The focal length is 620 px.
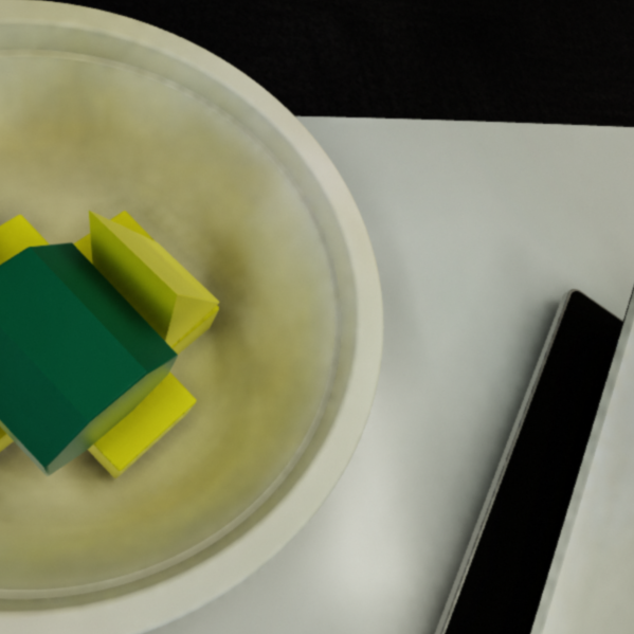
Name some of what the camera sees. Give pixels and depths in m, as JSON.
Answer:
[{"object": "dark green faceted block", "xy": [4, 346], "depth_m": 0.130}]

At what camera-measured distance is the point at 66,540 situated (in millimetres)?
153

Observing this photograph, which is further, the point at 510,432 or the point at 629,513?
the point at 510,432

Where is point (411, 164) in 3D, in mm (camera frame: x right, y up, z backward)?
(41, 66, -268)

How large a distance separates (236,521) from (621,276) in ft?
0.740

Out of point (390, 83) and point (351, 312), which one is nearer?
point (351, 312)

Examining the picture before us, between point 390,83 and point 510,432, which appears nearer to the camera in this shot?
point 510,432

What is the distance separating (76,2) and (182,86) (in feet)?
3.743

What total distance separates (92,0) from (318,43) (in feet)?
1.451

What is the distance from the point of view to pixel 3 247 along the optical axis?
0.174 meters

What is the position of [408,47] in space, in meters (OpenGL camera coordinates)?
(0.202, 0.599, -1.377)

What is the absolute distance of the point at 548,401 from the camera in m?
0.235

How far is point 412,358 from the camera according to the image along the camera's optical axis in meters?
0.235

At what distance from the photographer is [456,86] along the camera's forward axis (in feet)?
4.552

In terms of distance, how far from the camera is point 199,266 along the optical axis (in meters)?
0.212

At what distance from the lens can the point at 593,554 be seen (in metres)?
0.175

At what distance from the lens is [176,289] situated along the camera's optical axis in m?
0.141

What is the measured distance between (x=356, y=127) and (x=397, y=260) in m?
0.063
